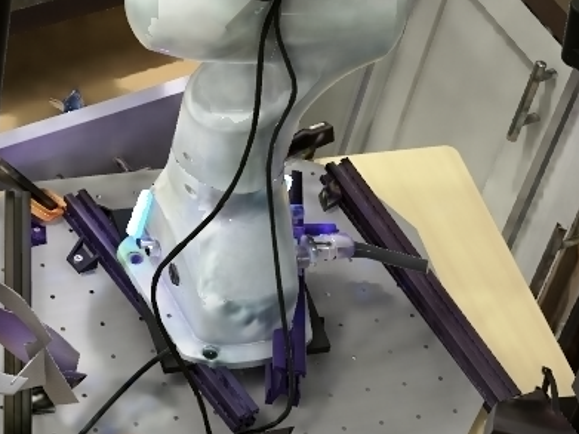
<question>what depth is the point at [256, 270] at
Give it in m.</question>
<answer>approximately 2.02 m</answer>
<question>what depth is the point at [222, 334] at
Give it in m.</question>
<answer>approximately 2.03 m</answer>
<question>what depth is the point at [524, 14] at
Give it in m.</question>
<answer>approximately 2.55 m</answer>
<question>what depth is the point at [335, 236] at
Give it in m.</question>
<answer>approximately 2.08 m</answer>
<question>what depth is the point at [279, 408] at
Give it in m.</question>
<answer>approximately 2.05 m</answer>
<question>what depth is the point at [156, 70] at
Give it in m.</question>
<answer>approximately 2.52 m</answer>
<question>What distance separates the point at [289, 319] from the camera (m)?</question>
<answer>approximately 2.06 m</answer>
<question>What is the true 3D distance from the point at [256, 270] to the point at [335, 236] (m)?</question>
<answer>approximately 0.10 m</answer>
